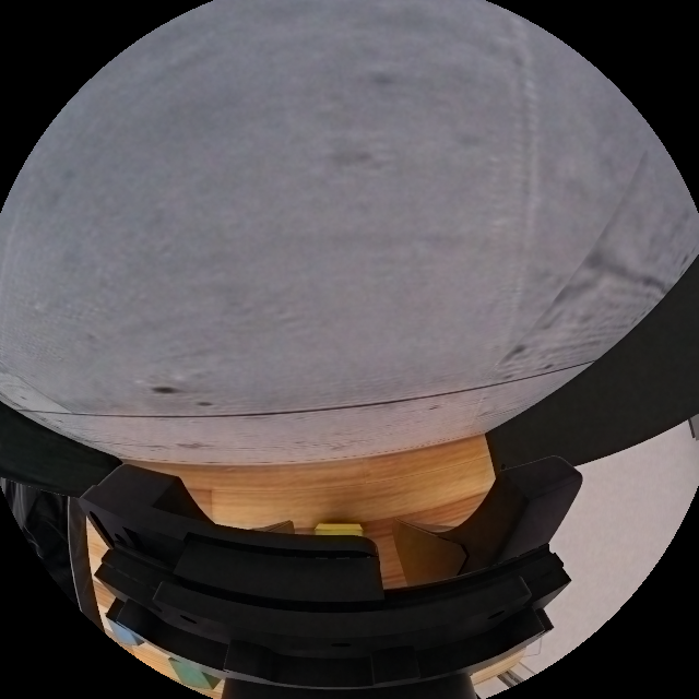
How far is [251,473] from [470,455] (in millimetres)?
168

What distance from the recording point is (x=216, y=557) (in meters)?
0.025

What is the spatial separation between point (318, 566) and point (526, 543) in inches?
1.95

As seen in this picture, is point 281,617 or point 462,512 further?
point 462,512

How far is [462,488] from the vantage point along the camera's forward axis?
16.3 cm

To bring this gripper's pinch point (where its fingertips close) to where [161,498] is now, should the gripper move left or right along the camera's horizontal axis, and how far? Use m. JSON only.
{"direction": "left", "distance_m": 0.032}

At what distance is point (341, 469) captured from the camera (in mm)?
172

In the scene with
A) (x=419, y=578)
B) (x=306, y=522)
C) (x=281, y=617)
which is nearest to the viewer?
(x=281, y=617)

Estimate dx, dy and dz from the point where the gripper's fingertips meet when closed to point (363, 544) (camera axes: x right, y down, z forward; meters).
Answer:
(0.006, -0.076, -0.098)

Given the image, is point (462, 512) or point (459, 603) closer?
point (459, 603)

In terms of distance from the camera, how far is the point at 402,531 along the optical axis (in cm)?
10.6

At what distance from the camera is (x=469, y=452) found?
178 mm

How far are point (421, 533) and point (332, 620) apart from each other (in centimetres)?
8.3

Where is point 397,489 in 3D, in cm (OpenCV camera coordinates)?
(3.4, 10.0, 16.4)

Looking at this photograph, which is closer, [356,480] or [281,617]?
[281,617]

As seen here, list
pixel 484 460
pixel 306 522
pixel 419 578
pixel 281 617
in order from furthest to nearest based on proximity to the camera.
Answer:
pixel 484 460
pixel 306 522
pixel 419 578
pixel 281 617

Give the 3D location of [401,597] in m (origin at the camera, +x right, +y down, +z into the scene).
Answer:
(0.008, 0.036, 0.025)

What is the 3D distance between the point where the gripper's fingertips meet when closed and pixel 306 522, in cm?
3.8

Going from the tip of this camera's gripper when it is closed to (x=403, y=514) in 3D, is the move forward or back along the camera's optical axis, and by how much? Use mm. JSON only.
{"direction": "forward", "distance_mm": 27}

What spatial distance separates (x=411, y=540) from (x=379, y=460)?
84mm

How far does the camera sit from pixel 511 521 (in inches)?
1.44

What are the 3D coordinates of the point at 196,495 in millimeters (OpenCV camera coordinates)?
(-118, 112, 152)

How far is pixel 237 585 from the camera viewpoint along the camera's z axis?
21mm

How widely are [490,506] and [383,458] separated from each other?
5.49 inches

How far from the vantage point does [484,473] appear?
0.168 metres

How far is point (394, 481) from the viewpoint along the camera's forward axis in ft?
0.550
